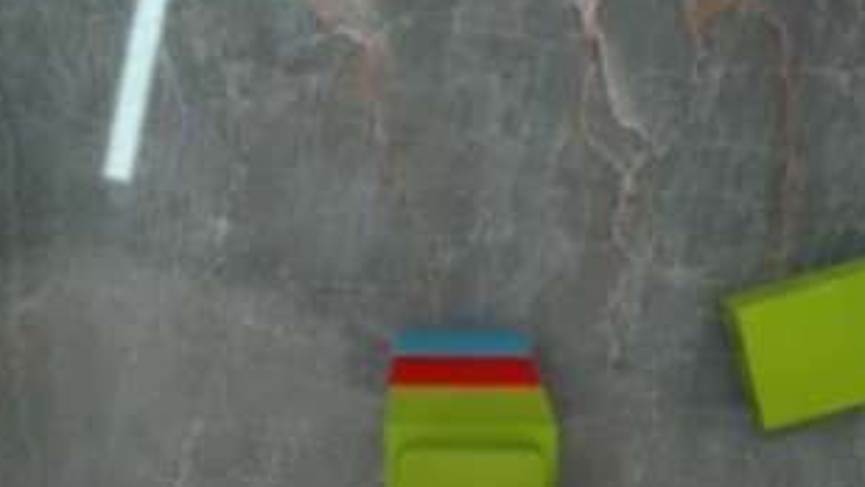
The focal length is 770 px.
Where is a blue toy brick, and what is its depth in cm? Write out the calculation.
Position in the image: (421, 342)
Endpoints: (394, 341), (526, 344)
Size in the image = sqrt((526 - 394)^2 + (344 - 341)^2) = 132 px
Real size: about 3.2 cm
Distance from the camera = focal length * real size / size in the image = 770 * 3.2 / 132 = 18.7 cm
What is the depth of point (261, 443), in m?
0.204
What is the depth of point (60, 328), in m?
0.199
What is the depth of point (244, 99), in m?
0.183
